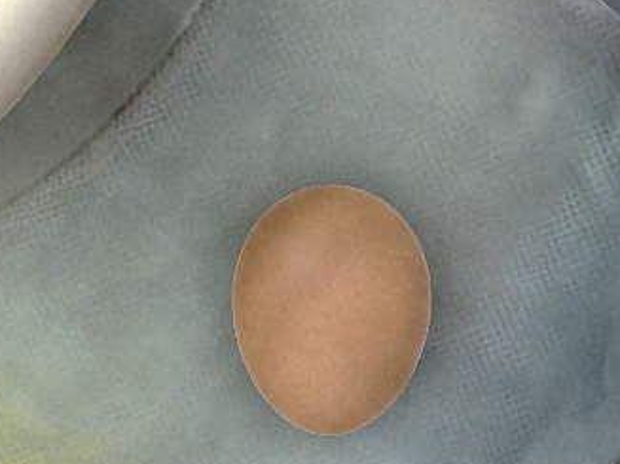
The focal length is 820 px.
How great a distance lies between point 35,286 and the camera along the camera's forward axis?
193 millimetres

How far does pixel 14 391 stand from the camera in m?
0.194

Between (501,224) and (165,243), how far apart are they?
7.9 cm

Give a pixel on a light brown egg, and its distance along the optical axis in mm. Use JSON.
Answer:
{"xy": [338, 266], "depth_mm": 153}

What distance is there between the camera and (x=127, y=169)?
19.2 cm

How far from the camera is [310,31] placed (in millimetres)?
191

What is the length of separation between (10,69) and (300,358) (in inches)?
2.99

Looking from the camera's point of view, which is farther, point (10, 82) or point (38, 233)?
point (38, 233)

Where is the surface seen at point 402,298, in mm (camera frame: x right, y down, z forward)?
(18, 13, 157)

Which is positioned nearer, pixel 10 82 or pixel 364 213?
pixel 10 82

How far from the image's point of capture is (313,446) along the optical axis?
19.5 cm

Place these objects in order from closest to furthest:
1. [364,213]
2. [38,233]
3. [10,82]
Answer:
[10,82]
[364,213]
[38,233]

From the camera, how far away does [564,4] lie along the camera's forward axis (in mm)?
191

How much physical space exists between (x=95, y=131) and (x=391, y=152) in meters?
0.070

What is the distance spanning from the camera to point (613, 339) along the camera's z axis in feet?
0.637

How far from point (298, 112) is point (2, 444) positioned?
4.24 inches

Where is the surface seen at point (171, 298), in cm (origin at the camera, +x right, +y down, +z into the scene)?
(-3.3, 1.6, 19.4)

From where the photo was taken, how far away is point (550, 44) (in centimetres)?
19.2
